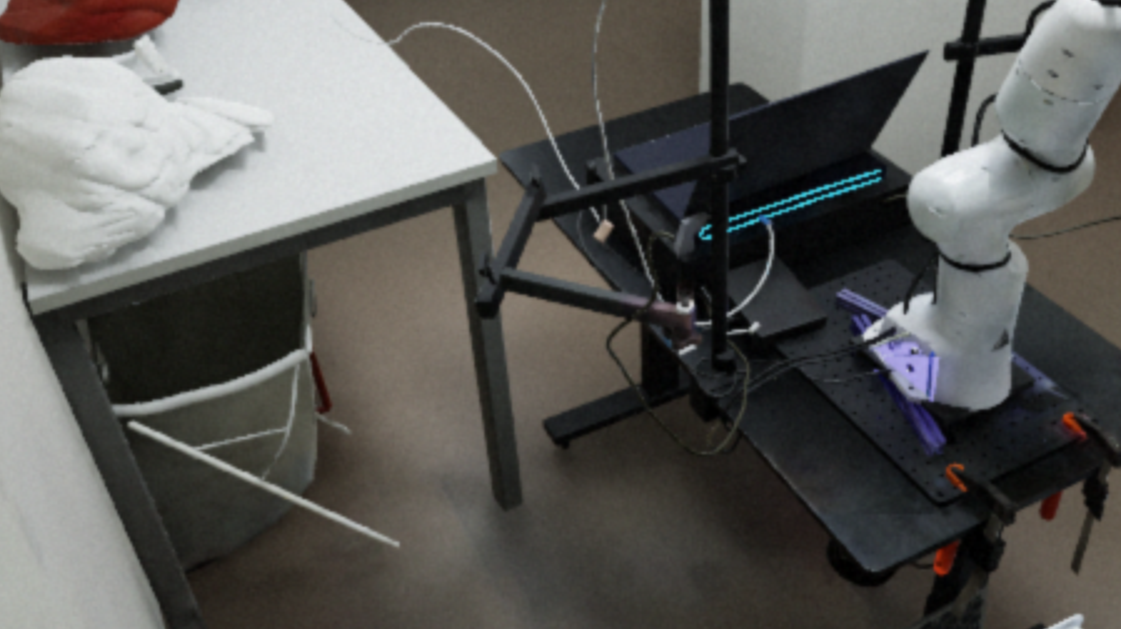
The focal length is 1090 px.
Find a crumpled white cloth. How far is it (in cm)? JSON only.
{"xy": [88, 151], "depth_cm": 167.6}
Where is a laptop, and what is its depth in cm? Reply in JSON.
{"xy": [815, 136], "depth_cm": 176.9}
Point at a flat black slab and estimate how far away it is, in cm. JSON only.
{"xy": [800, 313], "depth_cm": 172.3}
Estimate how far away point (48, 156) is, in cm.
168.4
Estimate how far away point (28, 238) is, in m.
1.694
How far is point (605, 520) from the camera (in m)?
2.448
